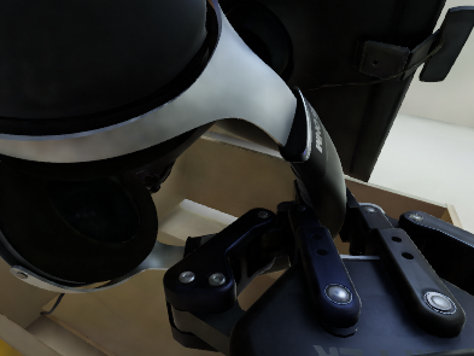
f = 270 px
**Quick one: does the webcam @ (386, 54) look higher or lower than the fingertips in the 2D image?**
Higher

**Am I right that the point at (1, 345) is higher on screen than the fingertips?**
No

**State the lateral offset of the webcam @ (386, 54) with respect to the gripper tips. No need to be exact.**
Right by 0.10 m

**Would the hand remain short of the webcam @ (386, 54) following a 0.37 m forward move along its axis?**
No

